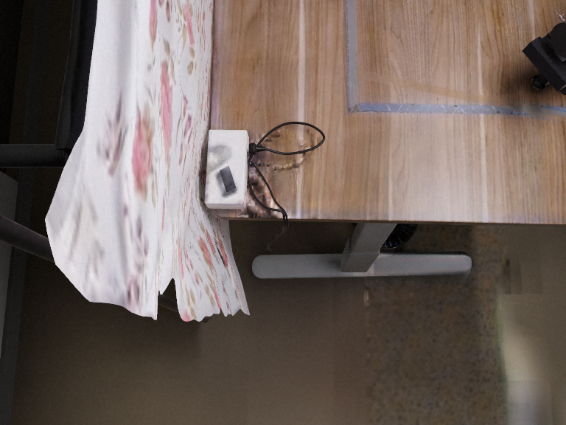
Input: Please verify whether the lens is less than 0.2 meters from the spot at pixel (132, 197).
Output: No
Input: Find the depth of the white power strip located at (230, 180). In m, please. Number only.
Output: 1.22
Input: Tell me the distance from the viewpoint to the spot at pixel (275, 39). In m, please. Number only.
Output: 1.33
